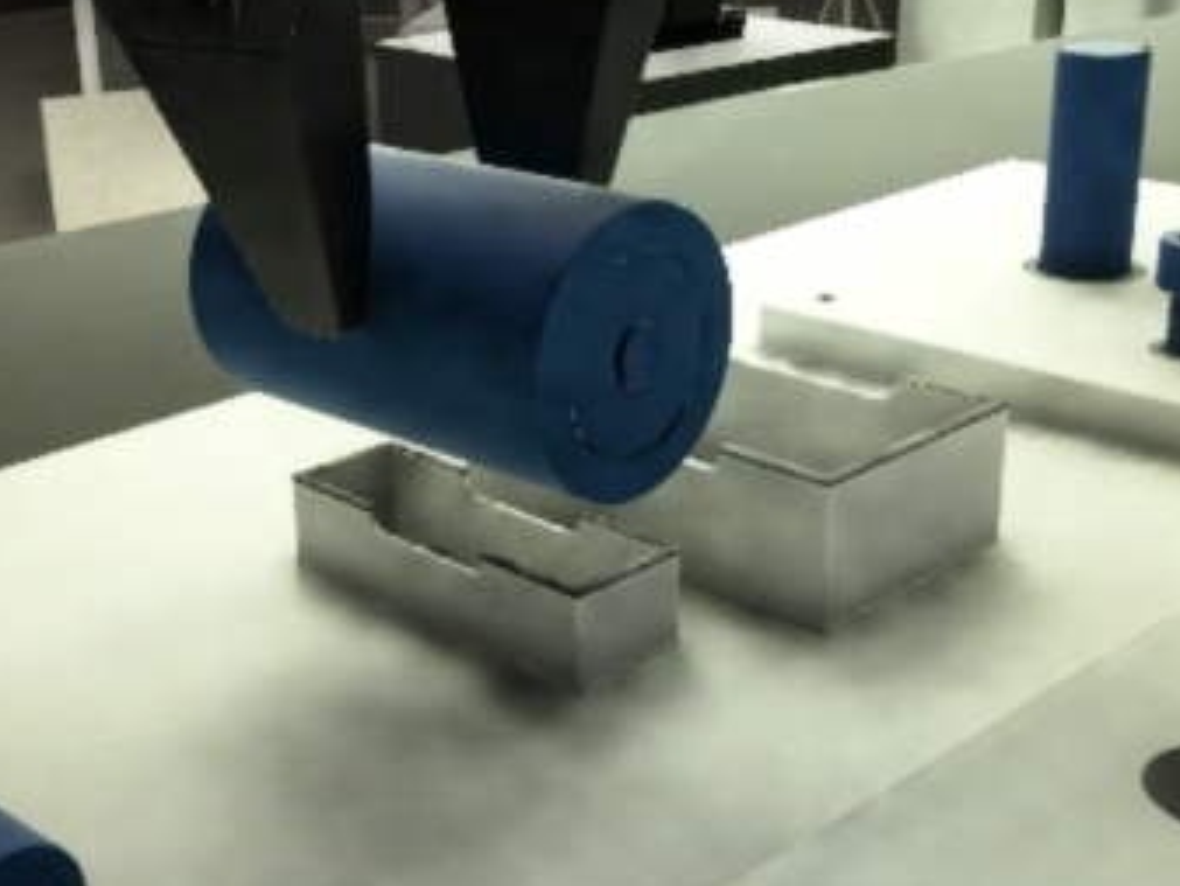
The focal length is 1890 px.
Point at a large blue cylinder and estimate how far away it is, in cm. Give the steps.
Position in the image: (628, 351)
Edges: (433, 450), (485, 165)
Apparent size = sqrt((485 - 433)^2 + (450 - 165)^2) = 290 px
Physical size ≈ 3.2 cm
Distance = focal length * physical size / apparent size = 1890 * 3.2 / 290 = 20.9 cm
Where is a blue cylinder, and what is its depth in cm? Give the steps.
Position in the image: (1087, 113)
Edges: (1085, 279), (1104, 42)
Apparent size = sqrt((1104 - 1085)^2 + (279 - 42)^2) = 238 px
Physical size ≈ 4.2 cm
Distance = focal length * physical size / apparent size = 1890 * 4.2 / 238 = 33.4 cm
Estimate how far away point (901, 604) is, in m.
0.241
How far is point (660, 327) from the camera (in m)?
0.203
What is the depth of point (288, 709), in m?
0.222
